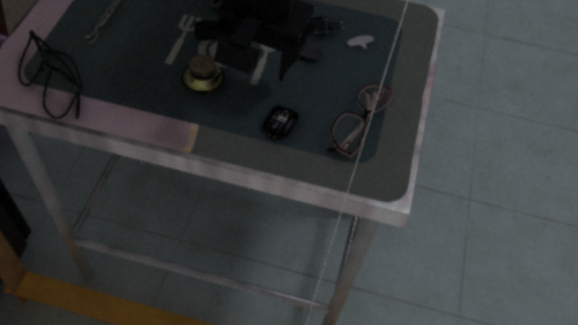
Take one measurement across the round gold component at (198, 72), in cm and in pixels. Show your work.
Actual span: about 5.1 cm
Endpoints: (189, 62), (216, 90)
Span in the image = sqrt((216 - 189)^2 + (90 - 62)^2) = 39 px
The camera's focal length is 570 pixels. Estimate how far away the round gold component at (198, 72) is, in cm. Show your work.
Depth = focal length * actual span / span in the image = 570 * 5.1 / 39 = 74.5 cm
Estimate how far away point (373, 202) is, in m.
0.69
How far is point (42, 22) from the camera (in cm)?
82.4
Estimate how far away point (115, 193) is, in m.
1.37
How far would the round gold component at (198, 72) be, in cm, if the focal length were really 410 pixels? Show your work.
Depth = focal length * actual span / span in the image = 410 * 5.1 / 39 = 53.6 cm
